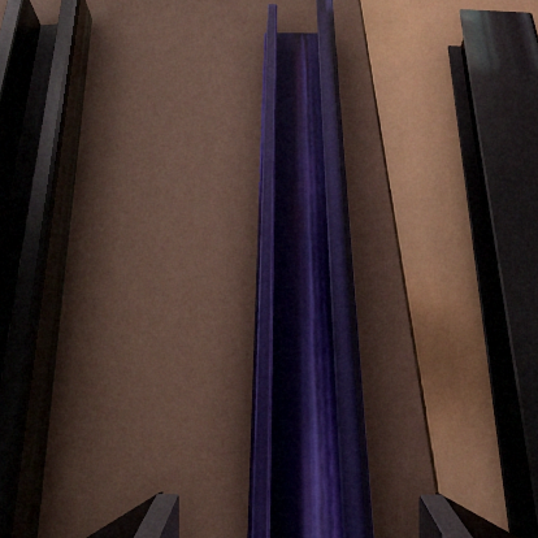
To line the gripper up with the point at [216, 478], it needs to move 2.7cm to the left.
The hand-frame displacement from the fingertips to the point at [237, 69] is 2.9cm to the left, 18.5cm up and 13.2cm forward.
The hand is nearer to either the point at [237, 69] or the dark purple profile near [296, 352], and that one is the dark purple profile near [296, 352].
